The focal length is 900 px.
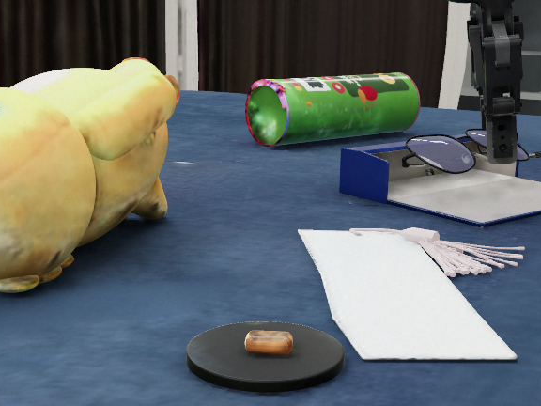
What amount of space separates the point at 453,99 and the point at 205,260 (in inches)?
52.65

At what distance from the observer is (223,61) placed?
156.7 cm

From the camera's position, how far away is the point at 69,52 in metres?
1.423

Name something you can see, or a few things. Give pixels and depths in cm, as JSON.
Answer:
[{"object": "green can", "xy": [312, 101], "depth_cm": 91.1}, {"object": "white bookmark", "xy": [402, 300], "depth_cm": 44.8}, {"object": "black framed eyeglasses", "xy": [444, 157], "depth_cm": 66.2}, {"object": "yellow plush toy", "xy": [60, 180], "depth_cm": 44.2}]

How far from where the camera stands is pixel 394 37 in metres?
1.700

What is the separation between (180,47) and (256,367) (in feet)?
4.048

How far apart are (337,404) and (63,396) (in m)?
0.103

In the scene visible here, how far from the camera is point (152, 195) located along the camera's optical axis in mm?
578

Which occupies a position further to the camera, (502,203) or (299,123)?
(299,123)

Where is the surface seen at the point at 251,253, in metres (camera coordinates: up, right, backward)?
(-0.030, -0.011, -0.534)

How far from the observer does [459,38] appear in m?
1.745

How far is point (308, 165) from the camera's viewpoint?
2.693 feet

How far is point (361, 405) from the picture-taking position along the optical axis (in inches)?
13.17

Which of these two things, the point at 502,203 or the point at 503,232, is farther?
the point at 502,203

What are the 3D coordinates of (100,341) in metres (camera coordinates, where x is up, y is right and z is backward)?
(-0.060, -0.074, -0.392)

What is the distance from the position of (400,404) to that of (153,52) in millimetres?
1205

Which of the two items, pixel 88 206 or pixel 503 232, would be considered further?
pixel 503 232

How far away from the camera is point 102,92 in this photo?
514 mm
